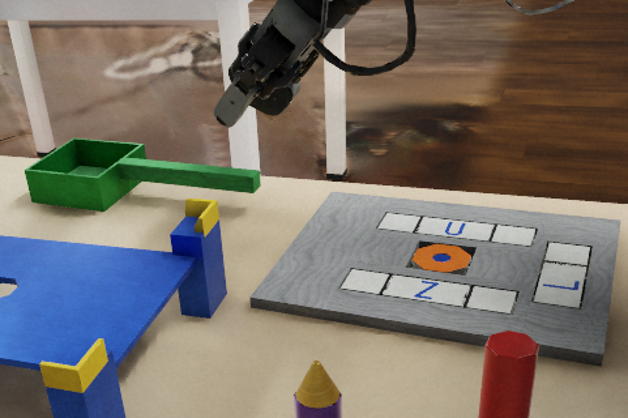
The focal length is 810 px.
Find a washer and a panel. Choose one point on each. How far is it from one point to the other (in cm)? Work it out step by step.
Washer: at (421, 263), depth ≈ 60.1 cm
Panel: at (324, 242), depth ≈ 64.3 cm
Difference in the image plane ≈ 6.8 cm
Depth difference = 64.3 - 60.1 = 4.2 cm
Straight-line distance = sqrt(difference in the image plane^2 + depth difference^2) = sqrt(6.8^2 + 4.2^2) = 8.0 cm
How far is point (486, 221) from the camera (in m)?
0.645
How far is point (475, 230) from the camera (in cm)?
63.5
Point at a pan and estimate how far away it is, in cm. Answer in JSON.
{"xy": [95, 179], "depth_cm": 73.8}
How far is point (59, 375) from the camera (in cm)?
42.1
